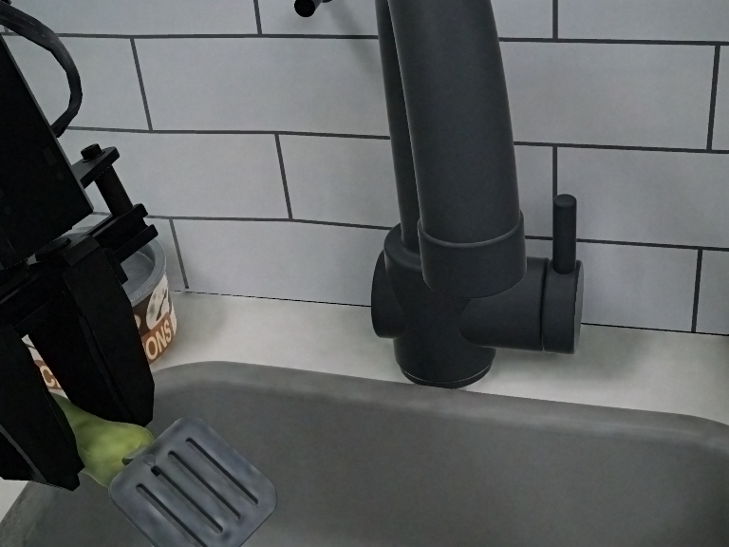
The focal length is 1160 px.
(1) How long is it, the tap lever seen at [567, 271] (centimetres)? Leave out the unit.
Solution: 5.4
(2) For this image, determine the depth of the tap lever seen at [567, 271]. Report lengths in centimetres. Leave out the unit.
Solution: 37.7
